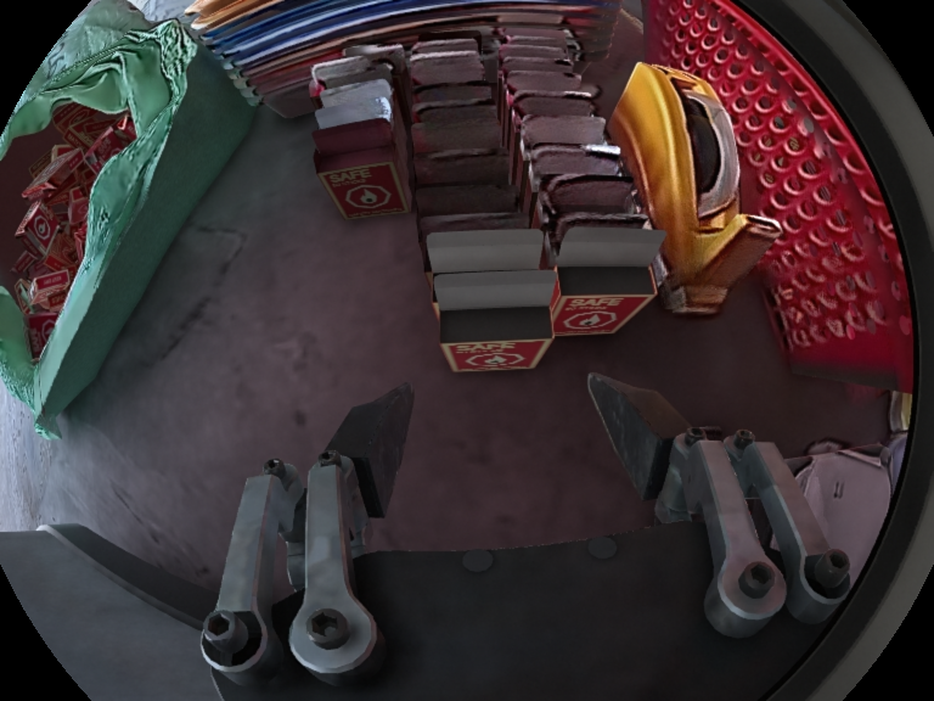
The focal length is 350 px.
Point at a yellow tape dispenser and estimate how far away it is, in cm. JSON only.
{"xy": [681, 121], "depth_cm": 17.5}
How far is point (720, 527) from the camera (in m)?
0.038
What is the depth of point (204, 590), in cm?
15.4
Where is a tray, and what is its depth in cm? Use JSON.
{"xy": [515, 5], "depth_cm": 20.8}
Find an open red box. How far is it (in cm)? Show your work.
Pixel: (494, 338)
Edge pixels: (439, 323), (552, 318)
Size in the image = √((552 − 439)² + (323 − 318)²) = 113 px
Real size ≈ 5.9 cm
Distance = focal length × real size / size in the image = 350 × 5.9 / 113 = 18.3 cm
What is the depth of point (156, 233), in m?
0.258
